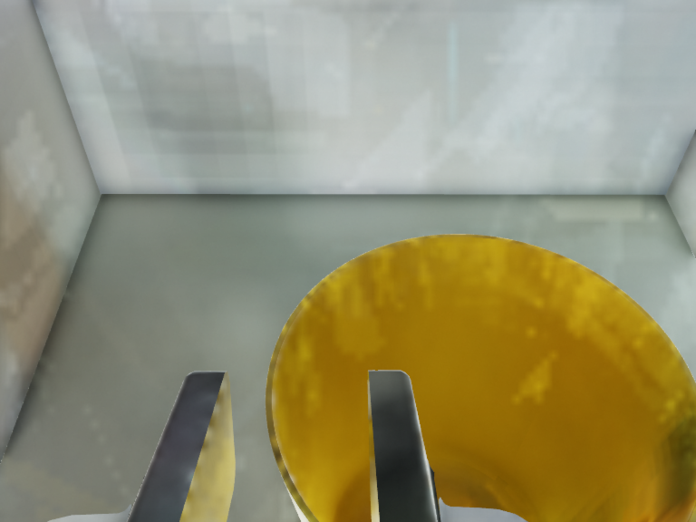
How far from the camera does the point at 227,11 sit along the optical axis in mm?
224

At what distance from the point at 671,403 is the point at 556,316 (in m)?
0.03

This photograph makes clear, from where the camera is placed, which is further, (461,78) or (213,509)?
(461,78)

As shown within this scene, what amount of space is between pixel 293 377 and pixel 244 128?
0.15 metres

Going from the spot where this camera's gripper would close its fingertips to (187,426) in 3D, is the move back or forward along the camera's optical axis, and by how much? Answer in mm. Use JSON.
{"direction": "back", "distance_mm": 19}

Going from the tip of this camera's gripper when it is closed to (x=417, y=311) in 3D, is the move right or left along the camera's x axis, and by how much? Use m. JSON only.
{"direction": "right", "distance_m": 0.024}

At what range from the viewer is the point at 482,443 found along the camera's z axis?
0.19 m

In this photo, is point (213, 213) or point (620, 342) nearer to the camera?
point (620, 342)

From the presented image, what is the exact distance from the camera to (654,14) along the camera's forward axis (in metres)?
0.23

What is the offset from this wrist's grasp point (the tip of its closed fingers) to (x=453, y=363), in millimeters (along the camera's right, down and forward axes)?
(35, 1, 66)

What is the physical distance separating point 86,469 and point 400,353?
0.337ft

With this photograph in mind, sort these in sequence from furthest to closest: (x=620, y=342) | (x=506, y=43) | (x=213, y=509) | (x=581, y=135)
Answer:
(x=581, y=135), (x=506, y=43), (x=620, y=342), (x=213, y=509)

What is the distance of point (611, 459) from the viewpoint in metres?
0.15

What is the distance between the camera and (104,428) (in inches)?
8.21

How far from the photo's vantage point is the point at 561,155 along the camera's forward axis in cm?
26.9

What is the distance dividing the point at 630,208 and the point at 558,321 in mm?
148

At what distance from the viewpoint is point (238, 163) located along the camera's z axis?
0.890ft

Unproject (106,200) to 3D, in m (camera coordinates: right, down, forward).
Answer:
(-0.100, -0.025, 0.280)

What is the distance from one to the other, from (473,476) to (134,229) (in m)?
0.16

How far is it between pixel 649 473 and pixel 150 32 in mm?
199

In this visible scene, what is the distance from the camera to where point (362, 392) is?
17.1 cm

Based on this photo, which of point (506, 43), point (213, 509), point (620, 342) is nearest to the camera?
point (213, 509)

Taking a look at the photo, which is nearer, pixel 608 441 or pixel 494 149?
pixel 608 441

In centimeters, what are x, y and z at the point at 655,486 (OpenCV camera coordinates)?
(5.8, 4.3, 12.7)

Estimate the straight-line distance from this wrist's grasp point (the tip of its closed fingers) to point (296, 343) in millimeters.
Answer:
29

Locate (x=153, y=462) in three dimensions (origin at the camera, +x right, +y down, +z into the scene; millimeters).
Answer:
(-24, 25, 82)

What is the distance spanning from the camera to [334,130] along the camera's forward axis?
260 millimetres
